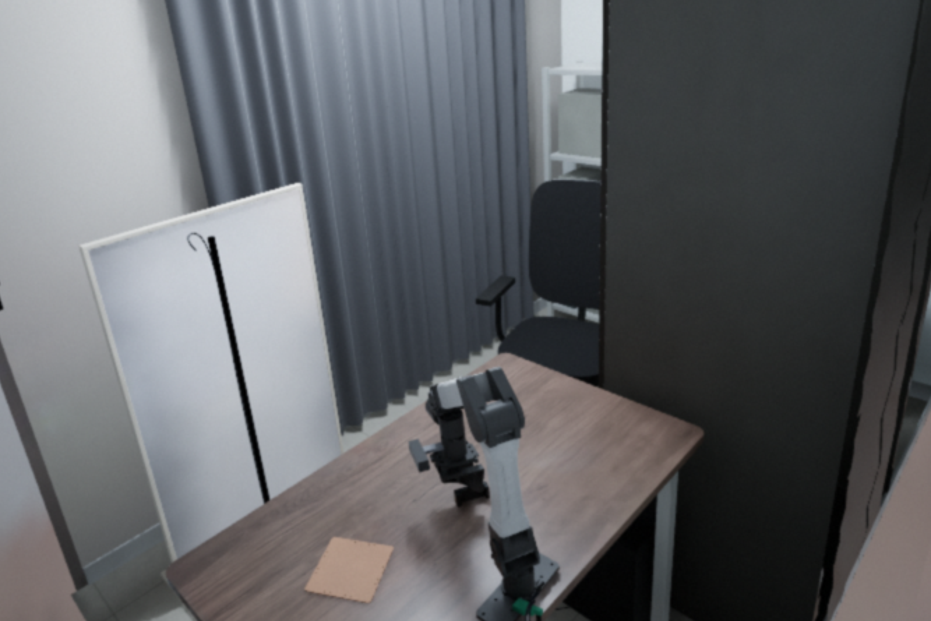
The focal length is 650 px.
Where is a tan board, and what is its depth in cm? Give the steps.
Position in the image: (334, 570)
Edges: (318, 562), (382, 575)
Size in pixels = sqrt((382 - 318)**2 + (575 - 562)**2) = 65 px
Real size ~ 14.8 cm
Distance = focal length * real size / size in pixels = 650 * 14.8 / 65 = 148.0 cm
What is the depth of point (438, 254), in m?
3.24
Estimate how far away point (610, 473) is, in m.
1.61
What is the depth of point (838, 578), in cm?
189.6
